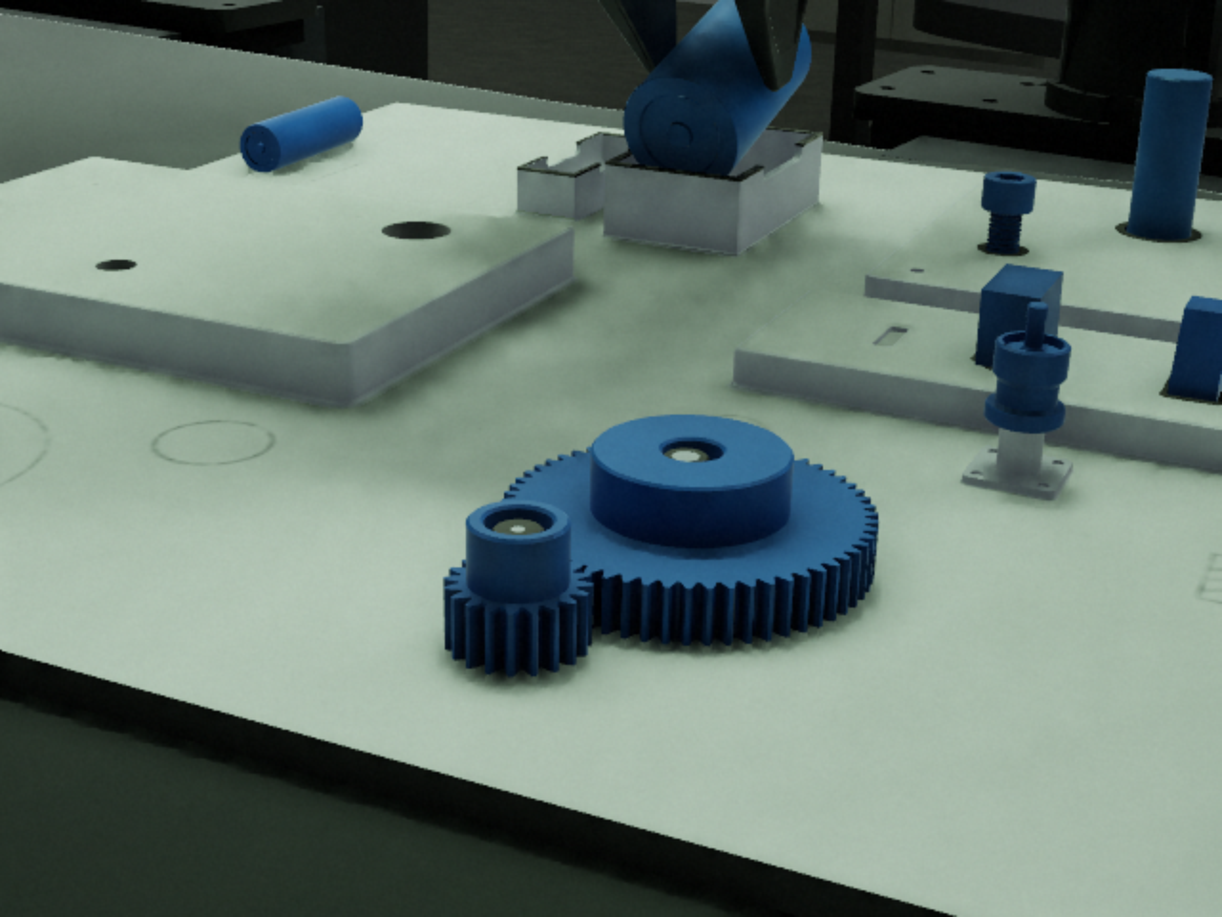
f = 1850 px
The physical width of the small blue gear @ 512,579 comes out to 2.3 centimetres.
The physical width of the blue cylinder @ 281,138 comes out to 1.5 centimetres.
In camera coordinates, the small blue gear @ 512,579 has a depth of 27.0 centimetres.
In this photo, of the small blue fastener @ 1001,191 and the blue stepped cylinder @ 1030,390, the more distant one is the small blue fastener.
